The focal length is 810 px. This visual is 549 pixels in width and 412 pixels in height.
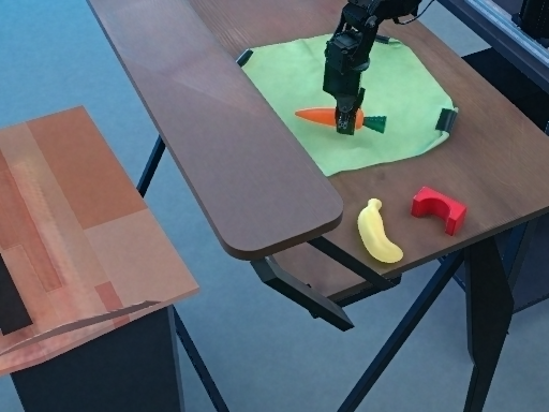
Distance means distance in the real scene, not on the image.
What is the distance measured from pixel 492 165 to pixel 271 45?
39.5 cm

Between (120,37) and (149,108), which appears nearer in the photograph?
(149,108)

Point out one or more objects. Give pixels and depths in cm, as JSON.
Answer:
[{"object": "orange carrot", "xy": [326, 116], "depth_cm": 107.0}, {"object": "yellow banana", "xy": [366, 225], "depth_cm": 95.2}, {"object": "red arch block", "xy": [425, 201], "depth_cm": 98.5}]

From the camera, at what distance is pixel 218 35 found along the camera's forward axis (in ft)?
4.159

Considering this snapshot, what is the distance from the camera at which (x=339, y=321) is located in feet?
2.935

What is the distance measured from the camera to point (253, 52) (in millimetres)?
1226

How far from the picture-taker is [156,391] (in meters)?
1.259

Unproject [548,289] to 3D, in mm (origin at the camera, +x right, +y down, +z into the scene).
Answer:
(562, 170, 1655)

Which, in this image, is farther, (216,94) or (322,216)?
(216,94)

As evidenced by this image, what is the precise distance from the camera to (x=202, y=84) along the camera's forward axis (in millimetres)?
971

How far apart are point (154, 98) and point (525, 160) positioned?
497 mm

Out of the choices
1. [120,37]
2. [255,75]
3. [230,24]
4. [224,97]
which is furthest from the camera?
[230,24]

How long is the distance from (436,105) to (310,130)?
190 mm

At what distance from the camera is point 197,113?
93.3 cm

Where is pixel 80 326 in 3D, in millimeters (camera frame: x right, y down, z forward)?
(-241, 150, 1005)

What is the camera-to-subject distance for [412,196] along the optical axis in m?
1.025

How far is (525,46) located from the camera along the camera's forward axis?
1271 millimetres

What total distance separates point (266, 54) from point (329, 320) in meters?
0.504
